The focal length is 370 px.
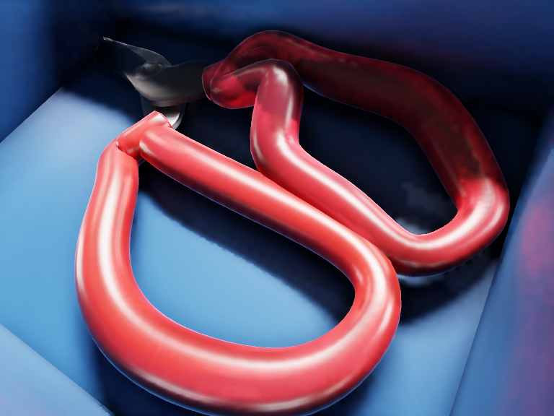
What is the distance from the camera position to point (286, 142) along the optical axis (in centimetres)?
10.3

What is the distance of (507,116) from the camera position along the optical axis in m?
0.12

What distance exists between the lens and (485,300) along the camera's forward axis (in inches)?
3.45

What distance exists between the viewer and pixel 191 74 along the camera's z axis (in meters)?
0.13

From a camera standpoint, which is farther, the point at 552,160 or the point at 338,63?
the point at 338,63

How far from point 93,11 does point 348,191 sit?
15.3 cm

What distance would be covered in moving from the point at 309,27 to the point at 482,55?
5.7 centimetres

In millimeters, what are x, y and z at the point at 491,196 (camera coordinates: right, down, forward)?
(50, -3, 86)

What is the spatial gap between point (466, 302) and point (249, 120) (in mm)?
91

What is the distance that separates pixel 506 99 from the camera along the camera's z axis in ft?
0.37

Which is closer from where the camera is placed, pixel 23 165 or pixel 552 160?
pixel 552 160

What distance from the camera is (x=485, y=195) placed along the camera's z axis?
0.09 metres

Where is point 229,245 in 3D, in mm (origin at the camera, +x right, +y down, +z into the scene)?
(-14, 11, 108)

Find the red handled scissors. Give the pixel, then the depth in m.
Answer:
(464, 150), 0.093 m

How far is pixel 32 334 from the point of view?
0.340 feet

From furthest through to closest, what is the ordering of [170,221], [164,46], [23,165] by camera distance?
1. [164,46]
2. [23,165]
3. [170,221]

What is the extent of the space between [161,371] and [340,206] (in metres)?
0.05

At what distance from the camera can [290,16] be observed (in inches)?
5.08
